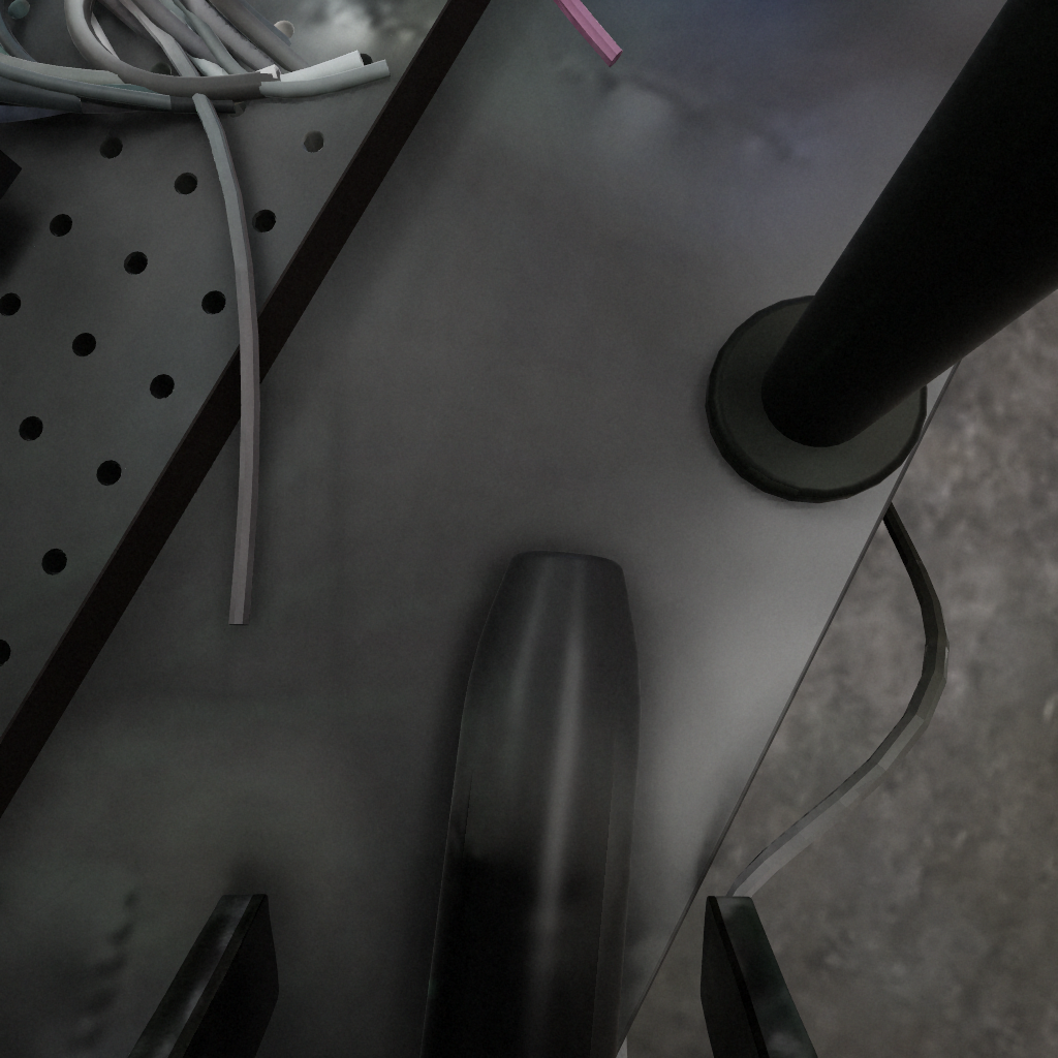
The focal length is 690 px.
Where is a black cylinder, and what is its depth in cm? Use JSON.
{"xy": [516, 967], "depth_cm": 12.6}
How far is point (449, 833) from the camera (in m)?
0.14
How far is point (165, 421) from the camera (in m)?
0.17
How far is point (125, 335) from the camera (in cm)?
18.0
